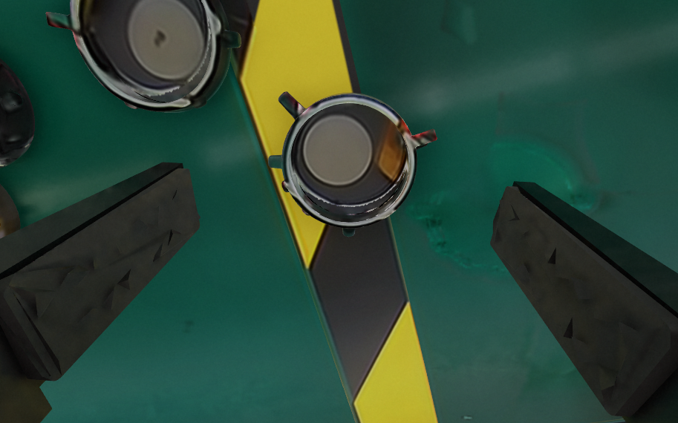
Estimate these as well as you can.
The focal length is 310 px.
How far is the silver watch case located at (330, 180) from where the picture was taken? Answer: 115 mm, roughly.
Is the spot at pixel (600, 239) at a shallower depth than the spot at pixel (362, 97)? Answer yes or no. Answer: Yes
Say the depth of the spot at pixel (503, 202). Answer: The camera is 64 mm from the spot at pixel (503, 202).
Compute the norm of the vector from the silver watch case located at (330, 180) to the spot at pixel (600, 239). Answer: About 83 mm.
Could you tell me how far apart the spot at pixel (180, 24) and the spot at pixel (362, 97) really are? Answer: Close to 64 mm.
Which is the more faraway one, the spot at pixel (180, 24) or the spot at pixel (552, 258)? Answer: Looks like the spot at pixel (180, 24).
